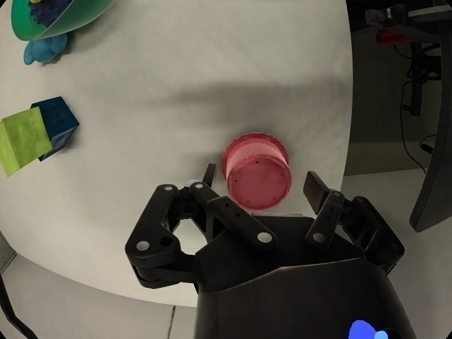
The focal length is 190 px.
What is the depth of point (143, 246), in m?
0.068
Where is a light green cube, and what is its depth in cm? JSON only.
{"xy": [21, 129], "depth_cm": 10.9}
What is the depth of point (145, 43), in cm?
15.8
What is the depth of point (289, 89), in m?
0.176
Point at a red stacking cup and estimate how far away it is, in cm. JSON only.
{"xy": [258, 179], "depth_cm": 15.6}
